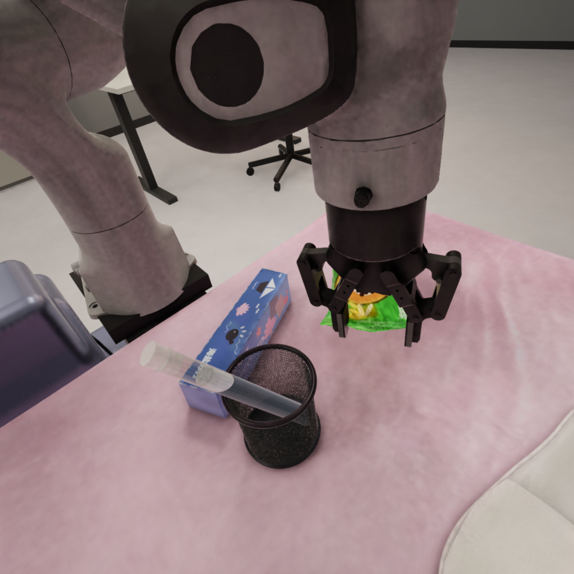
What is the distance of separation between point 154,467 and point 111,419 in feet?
0.308

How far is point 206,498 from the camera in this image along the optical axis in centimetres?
36.3

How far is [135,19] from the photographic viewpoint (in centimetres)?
15.9

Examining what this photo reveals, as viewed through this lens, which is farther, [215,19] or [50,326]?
[50,326]

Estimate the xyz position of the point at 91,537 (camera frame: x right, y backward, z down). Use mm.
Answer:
(-186, -350, 240)

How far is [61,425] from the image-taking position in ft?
1.467

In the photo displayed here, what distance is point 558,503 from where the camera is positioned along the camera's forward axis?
1.039ft

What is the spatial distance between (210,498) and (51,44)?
471mm

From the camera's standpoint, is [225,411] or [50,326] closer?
[225,411]

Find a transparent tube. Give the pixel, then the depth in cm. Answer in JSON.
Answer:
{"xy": [175, 364], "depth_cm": 28.6}

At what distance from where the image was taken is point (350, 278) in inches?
12.33

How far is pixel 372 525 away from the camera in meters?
0.328

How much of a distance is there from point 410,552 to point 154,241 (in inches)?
18.32

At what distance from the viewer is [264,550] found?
1.063ft

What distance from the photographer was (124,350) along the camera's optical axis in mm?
529

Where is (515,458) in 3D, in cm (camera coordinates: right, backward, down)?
(22.1, -35.4, 16.5)

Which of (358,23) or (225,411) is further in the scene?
(225,411)

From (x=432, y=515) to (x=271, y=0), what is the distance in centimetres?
39.2
